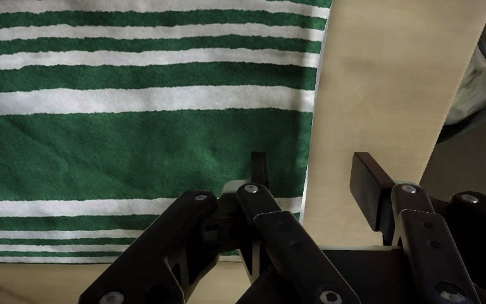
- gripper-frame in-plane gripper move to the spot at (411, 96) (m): 0.054 to the right, then 0.033 up
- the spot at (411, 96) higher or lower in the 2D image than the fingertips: higher
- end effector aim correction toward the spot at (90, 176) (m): 0.120 to the left, then 0.014 down
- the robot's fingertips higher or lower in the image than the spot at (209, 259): higher
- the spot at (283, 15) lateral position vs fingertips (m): 0.015 to the left
